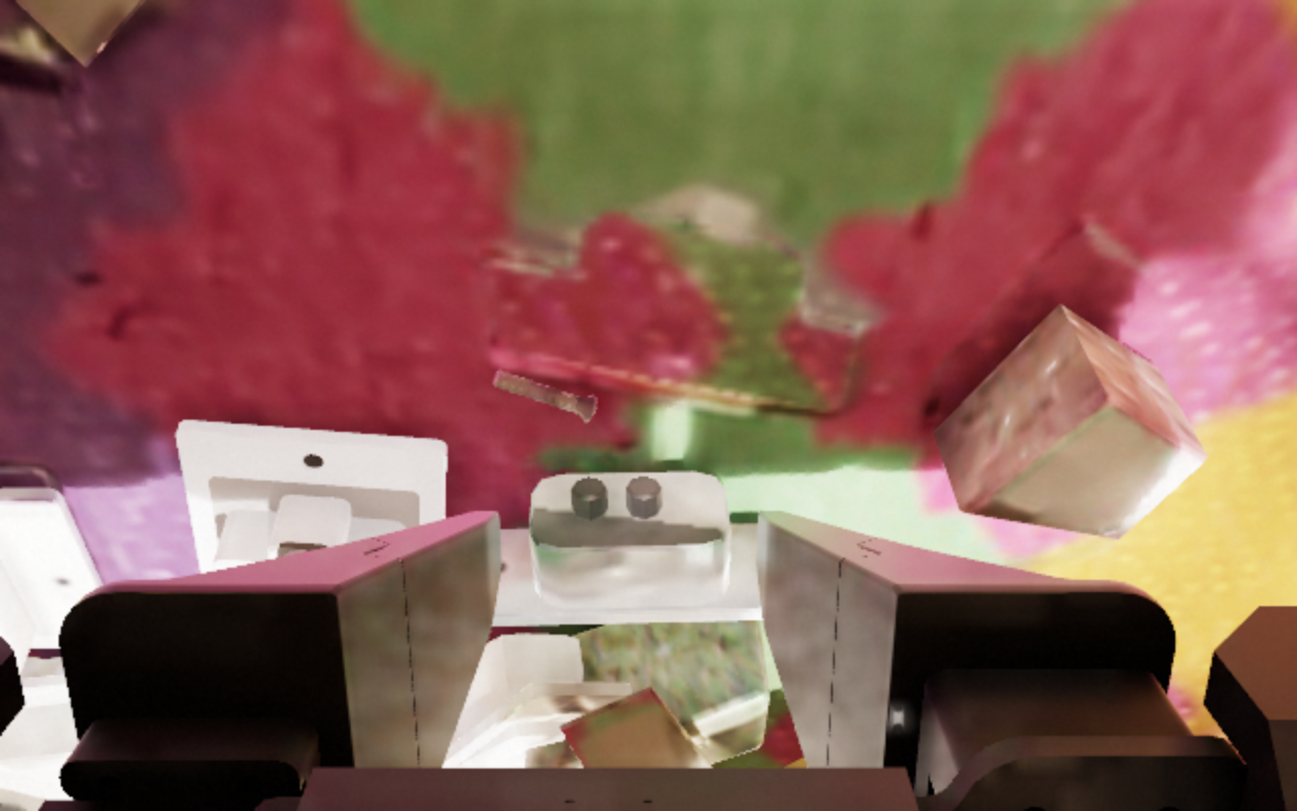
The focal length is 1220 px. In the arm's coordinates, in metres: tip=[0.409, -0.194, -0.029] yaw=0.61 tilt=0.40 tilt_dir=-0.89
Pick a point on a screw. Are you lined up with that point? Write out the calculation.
Screw: pixel (513, 382)
Going straight down, the gripper lands at: (628, 501)
Error right in the picture ≈ -0.018 m
Error up in the picture ≈ 0.019 m
Picture right, in the arm's axes = (cos(yaw), sin(yaw)) = (cos(0.61), sin(0.61)) = (0.820, 0.573)
Picture up, in the arm's axes = (-sin(yaw), cos(yaw)) = (-0.573, 0.820)
Move = error right · picture right + error up · picture up = -0.018 · (0.820, 0.573) + 0.019 · (-0.573, 0.820) = (-0.026, 0.005) m
New position = tip + move = (0.409, -0.194) + (-0.026, 0.005) = (0.383, -0.189) m
Distance to move = √((-0.026)² + 0.005²) = 0.026 m
Lined up (within 0.02 m)? 0.026 ≥ 0.02, so no
